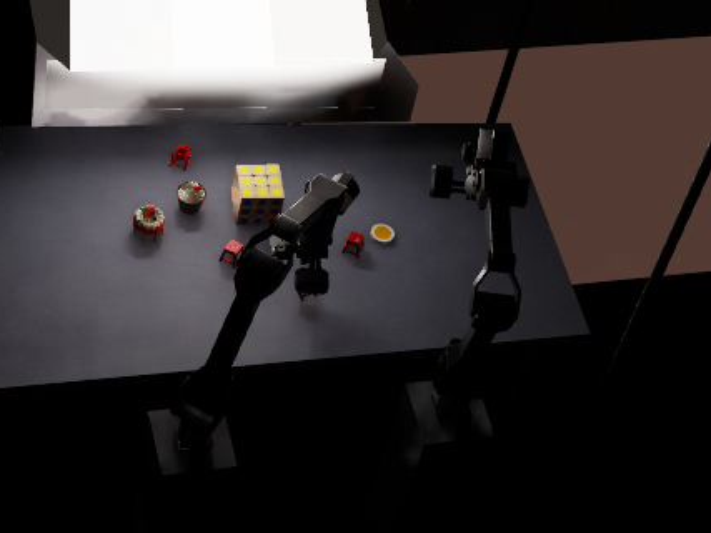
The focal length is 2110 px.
Taking the toy cupcake located at 187,200 as the reference, the spot at 625,467 is farther away by 0.76 metres.
The distance separating the spot at 528,468 and the puzzle cube located at 257,209 is roughly 1.09 metres.
The spot at 528,468 lies at roughly 4.88 metres from the camera.
The real-world distance between the toy cupcake located at 187,200 and the spot at 337,307 is approximately 0.37 metres.
The distance between the lens and the puzzle cube located at 257,209 is 4.18 metres.
The z-distance from the camera to the spot at 49,190 is 4.18 metres.
